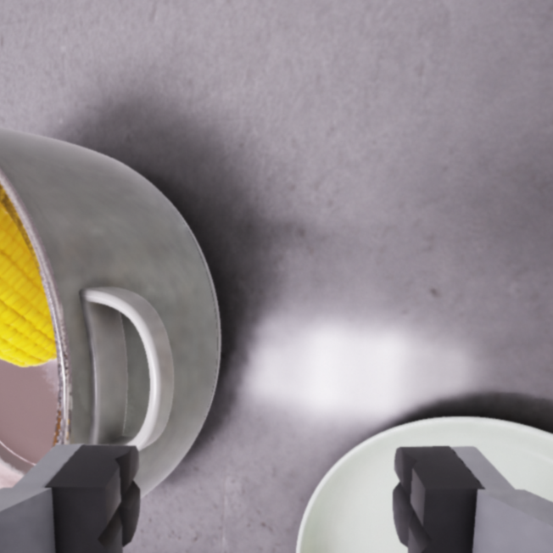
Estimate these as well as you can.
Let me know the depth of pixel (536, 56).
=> 23.0 centimeters.
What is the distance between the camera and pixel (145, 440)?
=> 17.2 centimeters.
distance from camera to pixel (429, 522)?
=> 7.1 centimeters.
